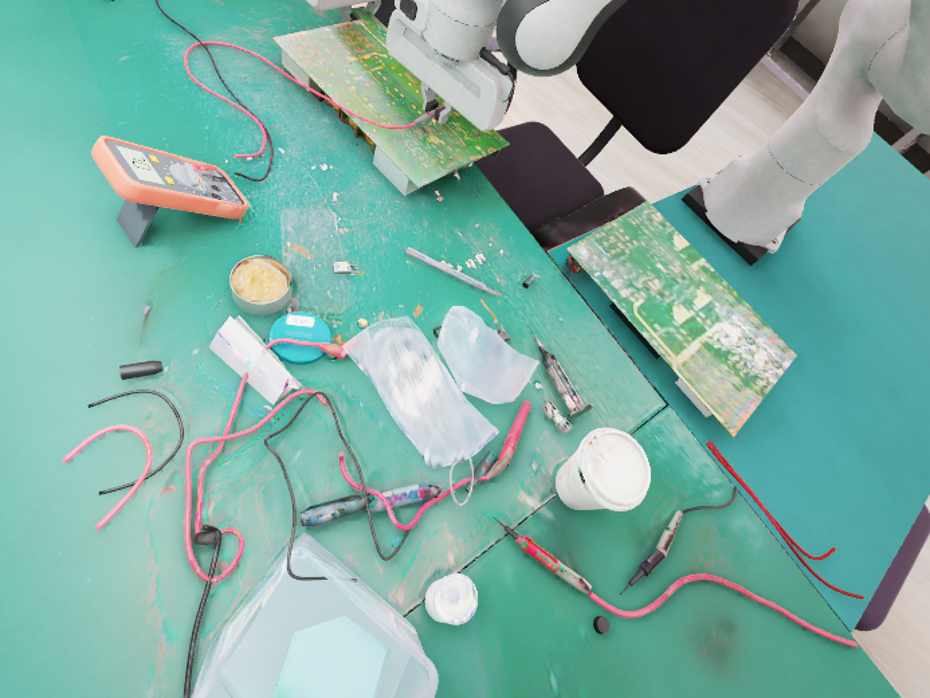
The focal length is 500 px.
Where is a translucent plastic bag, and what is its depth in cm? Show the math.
Position in the image: (489, 381)
Opposite edges: (440, 330), (521, 391)
Size in the image = √((521 − 440)² + (391 − 330)²) = 101 px
Physical size ≈ 12.2 cm
Depth = focal length × physical size / size in the image = 500 × 12.2 / 101 = 60.4 cm
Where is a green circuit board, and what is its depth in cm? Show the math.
Position in the image: (717, 355)
Opposite edges: (601, 228), (763, 398)
Size in the image = √((763 − 601)² + (398 − 228)²) = 235 px
Physical size ≈ 32.9 cm
Depth = focal length × physical size / size in the image = 500 × 32.9 / 235 = 70.0 cm
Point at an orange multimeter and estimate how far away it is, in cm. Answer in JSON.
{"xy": [153, 176], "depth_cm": 51.6}
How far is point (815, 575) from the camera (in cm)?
60.8
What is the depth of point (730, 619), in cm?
55.2
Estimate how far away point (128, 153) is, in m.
0.513
